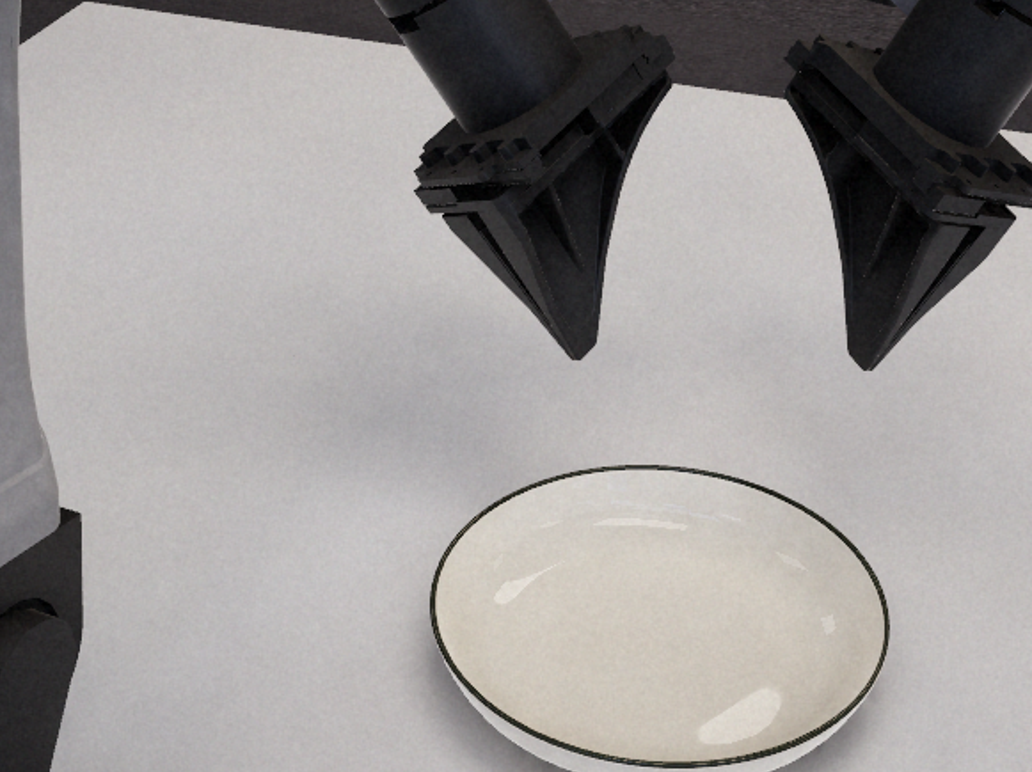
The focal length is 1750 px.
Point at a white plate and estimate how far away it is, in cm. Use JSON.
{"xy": [555, 636], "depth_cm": 70.4}
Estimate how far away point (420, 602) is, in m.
0.73
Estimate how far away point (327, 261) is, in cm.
98.3
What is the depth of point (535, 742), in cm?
62.5
